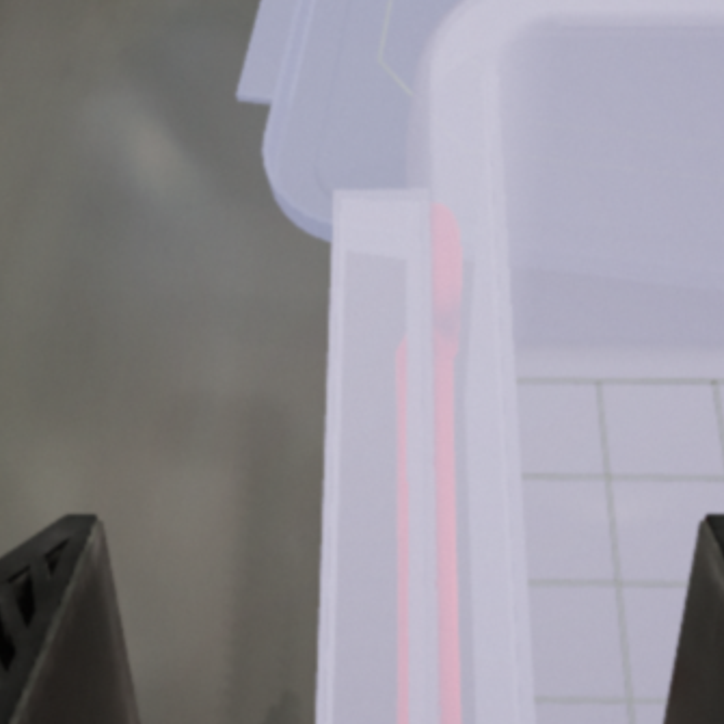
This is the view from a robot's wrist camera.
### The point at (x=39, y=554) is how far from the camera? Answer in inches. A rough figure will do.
The depth is 3 in.

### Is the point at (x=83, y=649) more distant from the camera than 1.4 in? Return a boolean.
True

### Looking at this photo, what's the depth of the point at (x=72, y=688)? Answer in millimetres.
Somewhere near 71 mm.

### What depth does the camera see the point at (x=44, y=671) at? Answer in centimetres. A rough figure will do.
The camera is 7 cm from the point at (x=44, y=671).

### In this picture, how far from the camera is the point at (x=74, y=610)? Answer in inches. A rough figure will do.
Its depth is about 3 in.

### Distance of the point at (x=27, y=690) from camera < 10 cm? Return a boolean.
True

